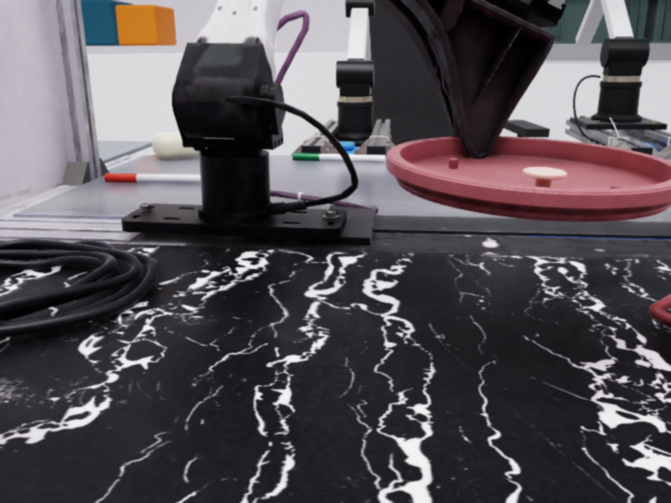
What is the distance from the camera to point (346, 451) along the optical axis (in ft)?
0.879

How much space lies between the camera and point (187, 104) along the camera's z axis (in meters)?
0.519

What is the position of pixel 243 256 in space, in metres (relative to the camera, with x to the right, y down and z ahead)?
(-0.075, 0.004, 0.523)

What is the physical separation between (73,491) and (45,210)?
50.5 centimetres

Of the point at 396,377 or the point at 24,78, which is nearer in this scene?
the point at 396,377

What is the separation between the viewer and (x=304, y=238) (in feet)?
1.830

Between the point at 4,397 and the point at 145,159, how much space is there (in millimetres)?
737

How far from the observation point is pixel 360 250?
1.808 feet

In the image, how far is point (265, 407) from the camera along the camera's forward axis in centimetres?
30.2

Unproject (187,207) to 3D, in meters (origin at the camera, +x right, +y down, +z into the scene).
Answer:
(-0.144, -0.043, 0.623)

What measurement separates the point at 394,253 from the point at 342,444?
0.272 m

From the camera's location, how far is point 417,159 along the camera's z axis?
1.203ft

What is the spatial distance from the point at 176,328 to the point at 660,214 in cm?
51.5

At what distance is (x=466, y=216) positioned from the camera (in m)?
0.653

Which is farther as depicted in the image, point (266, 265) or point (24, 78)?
point (24, 78)

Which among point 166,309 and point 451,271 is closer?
point 166,309

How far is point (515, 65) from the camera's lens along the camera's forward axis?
372 millimetres
